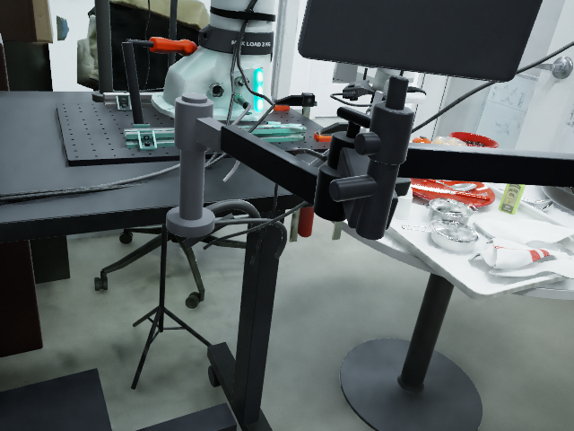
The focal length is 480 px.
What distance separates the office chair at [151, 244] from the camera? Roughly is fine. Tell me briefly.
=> The office chair at [151, 244] lies at roughly 2.1m from the camera.
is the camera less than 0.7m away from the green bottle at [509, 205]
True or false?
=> false
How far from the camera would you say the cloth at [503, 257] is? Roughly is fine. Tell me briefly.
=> The cloth at [503, 257] has a depth from the camera of 0.9m.
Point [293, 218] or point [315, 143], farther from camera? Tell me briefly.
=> Of the two, point [293, 218] and point [315, 143], the farther is point [293, 218].
